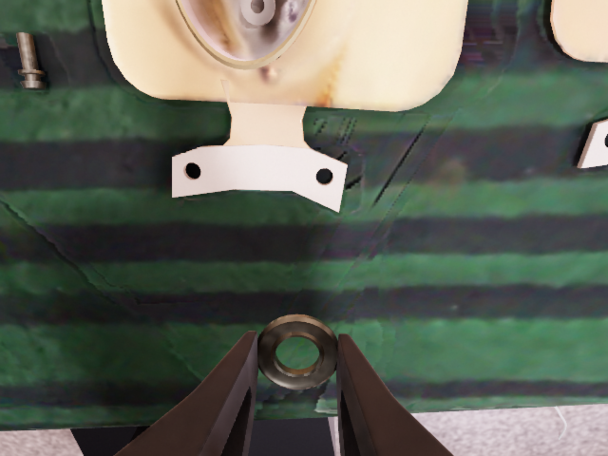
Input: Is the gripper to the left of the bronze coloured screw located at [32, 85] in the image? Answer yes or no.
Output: No
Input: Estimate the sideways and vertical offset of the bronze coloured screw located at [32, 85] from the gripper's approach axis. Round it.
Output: Left: 0.10 m; up: 0.07 m
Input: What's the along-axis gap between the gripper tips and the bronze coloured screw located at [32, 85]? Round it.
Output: Roughly 0.06 m
